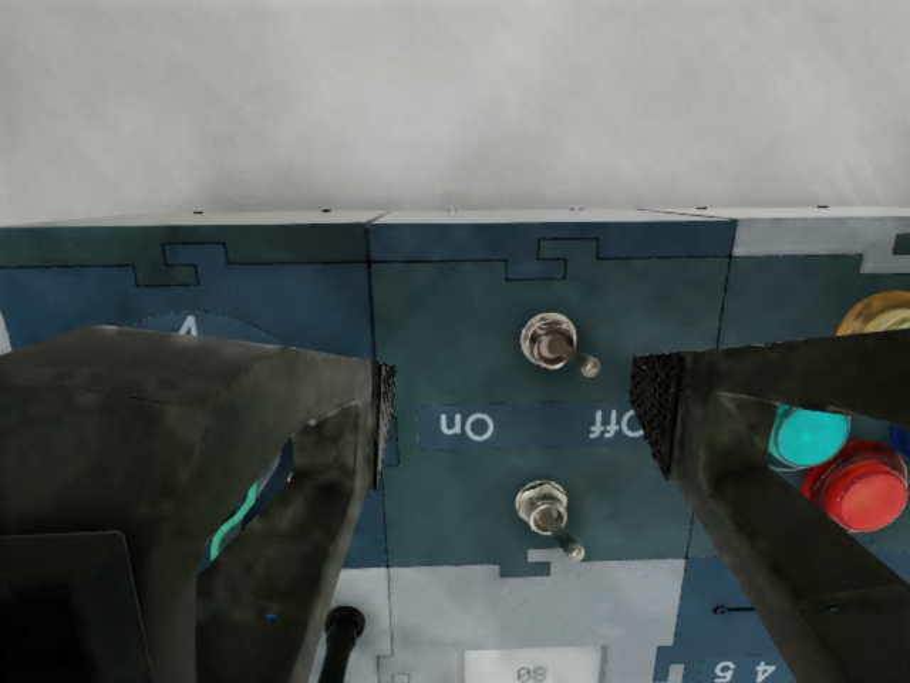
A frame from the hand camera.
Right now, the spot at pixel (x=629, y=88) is 15.6 centimetres from the gripper tips.
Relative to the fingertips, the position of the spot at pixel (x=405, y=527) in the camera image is lower.
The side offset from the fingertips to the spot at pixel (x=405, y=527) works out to 2.9 centimetres to the left.
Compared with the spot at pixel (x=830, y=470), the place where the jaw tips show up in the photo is higher.
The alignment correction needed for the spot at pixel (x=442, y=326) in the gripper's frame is 1.7 centimetres to the left and 0.7 centimetres up.
